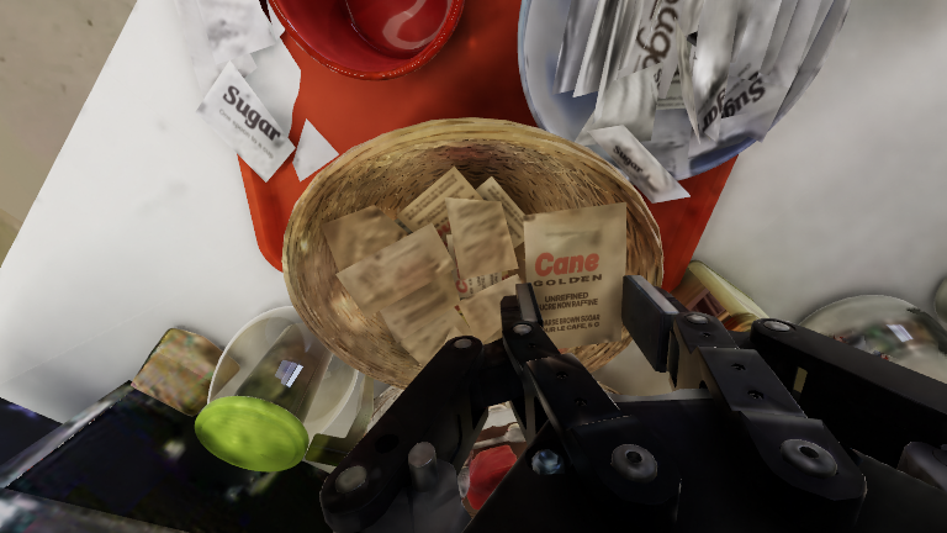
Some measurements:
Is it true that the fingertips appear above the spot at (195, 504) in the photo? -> Yes.
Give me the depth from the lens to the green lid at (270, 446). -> Looks like 285 millimeters.
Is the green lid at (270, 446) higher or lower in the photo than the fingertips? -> The green lid at (270, 446) is lower in the photo.
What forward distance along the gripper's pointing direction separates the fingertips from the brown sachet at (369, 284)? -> 94 millimeters along the approach axis.
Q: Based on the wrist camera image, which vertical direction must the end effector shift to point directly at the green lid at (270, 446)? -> Down, in the camera frame.
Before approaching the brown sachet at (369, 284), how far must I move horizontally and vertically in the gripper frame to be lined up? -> You'd move 117 millimeters left and 31 millimeters down.
